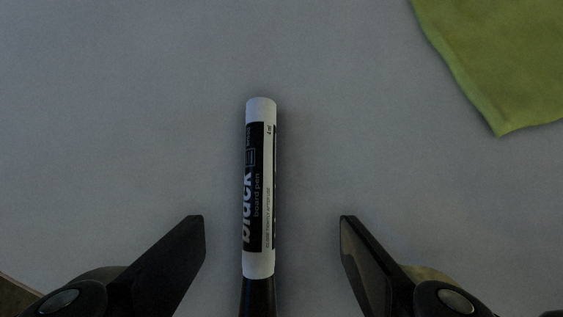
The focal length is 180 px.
Lateral shift needed to align the end effector with point column 518, row 111 in cm? Format: JSON Count right as positive.

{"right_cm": 15.0}

Point column 518, row 111 — how far ahead of the fingertips along the approach axis in cm? Format: JSON

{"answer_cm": 3.5}

Is point column 409, row 260 located on the left relative to the gripper in this image? Format: JSON

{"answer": false}

How much must you move, and which ways, to put your fingers on point column 562, row 133 in cm? Format: JSON Positive means right and down and forward.

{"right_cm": 18.2, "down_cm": -4.4, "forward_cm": 3.7}

Along the direction of approach, how far does point column 409, row 260 lie ahead of the tips in cm? Format: JSON

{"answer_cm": 1.1}

